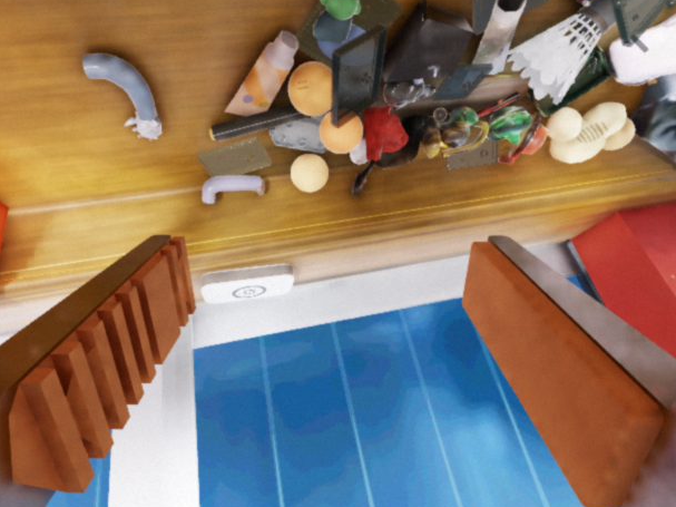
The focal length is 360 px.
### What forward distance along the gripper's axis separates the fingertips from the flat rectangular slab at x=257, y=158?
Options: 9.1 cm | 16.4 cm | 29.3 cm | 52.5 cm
29.3 cm

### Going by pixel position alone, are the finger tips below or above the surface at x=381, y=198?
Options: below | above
below

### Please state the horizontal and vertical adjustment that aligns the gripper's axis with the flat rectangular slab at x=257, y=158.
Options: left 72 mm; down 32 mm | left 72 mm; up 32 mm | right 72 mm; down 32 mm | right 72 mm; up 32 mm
left 72 mm; down 32 mm

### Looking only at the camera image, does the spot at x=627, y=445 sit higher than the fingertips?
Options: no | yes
no

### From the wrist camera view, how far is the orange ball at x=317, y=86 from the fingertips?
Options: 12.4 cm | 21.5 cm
21.5 cm

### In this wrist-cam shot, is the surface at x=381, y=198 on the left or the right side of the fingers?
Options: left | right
right

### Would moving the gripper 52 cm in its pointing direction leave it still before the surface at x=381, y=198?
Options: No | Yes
No

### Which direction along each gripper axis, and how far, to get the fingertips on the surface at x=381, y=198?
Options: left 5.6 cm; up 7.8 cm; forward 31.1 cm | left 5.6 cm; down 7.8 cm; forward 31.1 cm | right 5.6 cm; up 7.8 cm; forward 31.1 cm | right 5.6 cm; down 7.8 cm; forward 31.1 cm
right 5.6 cm; down 7.8 cm; forward 31.1 cm

